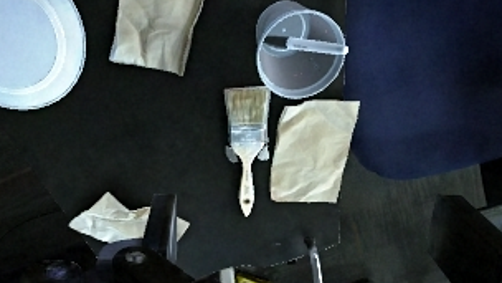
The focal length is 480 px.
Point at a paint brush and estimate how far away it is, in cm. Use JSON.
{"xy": [241, 115], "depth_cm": 65.0}
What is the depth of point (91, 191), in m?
0.73
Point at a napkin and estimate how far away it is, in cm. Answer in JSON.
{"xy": [294, 172], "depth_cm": 71.1}
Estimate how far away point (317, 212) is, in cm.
75.6
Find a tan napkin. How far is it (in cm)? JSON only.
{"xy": [152, 12], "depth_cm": 58.6}
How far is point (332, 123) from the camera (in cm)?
66.6
